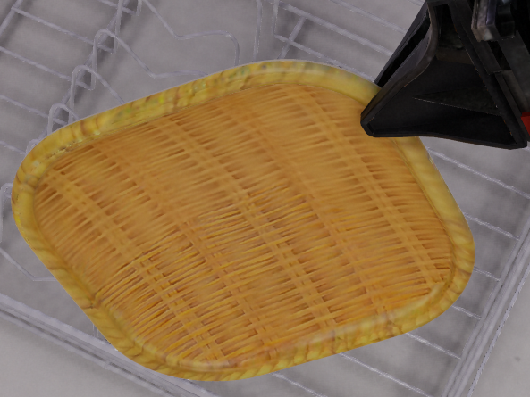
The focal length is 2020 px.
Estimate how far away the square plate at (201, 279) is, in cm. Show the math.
Physical size: about 20.2 cm
Edges: (61, 285), (434, 161)
Size in the image = sqrt((434 - 61)^2 + (285 - 161)^2) = 393 px
Distance from the camera = focal length * physical size / size in the image = 2020 * 20.2 / 393 = 103.8 cm
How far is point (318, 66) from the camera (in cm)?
91.1
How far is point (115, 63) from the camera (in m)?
1.340
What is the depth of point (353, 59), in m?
1.351
